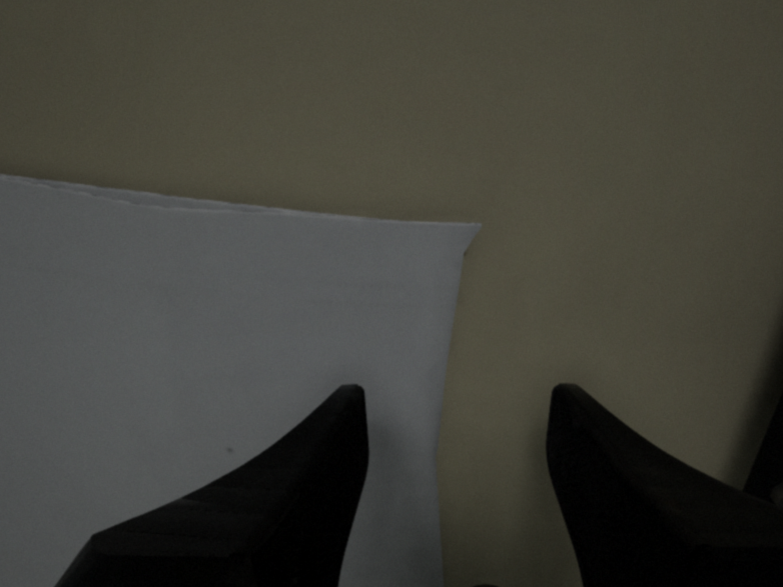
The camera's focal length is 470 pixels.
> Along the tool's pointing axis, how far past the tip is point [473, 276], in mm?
About 24 millimeters.
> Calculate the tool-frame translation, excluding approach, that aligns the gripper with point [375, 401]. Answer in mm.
You'd move 26 millimeters left and 11 millimeters down.
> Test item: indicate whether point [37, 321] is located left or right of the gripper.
left
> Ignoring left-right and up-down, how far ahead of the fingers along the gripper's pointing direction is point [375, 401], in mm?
24 millimeters in the pointing direction.
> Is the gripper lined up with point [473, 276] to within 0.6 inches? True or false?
false
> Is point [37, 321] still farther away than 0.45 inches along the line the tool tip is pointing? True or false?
true
